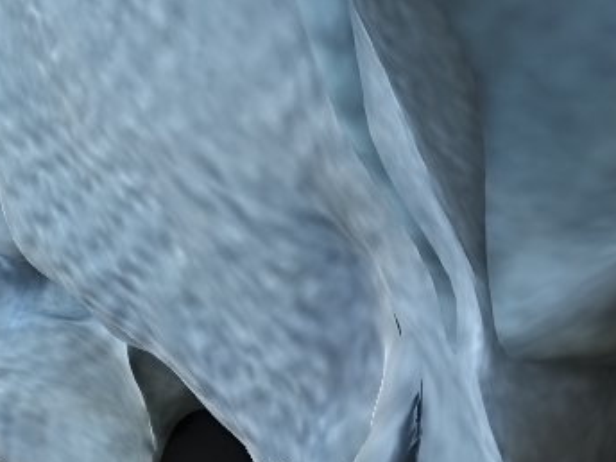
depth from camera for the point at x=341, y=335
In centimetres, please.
approx. 14.9 cm
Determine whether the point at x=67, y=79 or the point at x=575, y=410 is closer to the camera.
the point at x=575, y=410
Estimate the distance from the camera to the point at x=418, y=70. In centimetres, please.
approx. 12.3 cm
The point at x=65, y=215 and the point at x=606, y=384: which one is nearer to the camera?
the point at x=606, y=384
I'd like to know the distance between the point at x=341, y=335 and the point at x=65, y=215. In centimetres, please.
approx. 3.8 cm
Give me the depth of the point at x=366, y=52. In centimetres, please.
approx. 12.2 cm
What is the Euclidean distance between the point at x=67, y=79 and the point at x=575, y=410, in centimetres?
approx. 6.6 cm
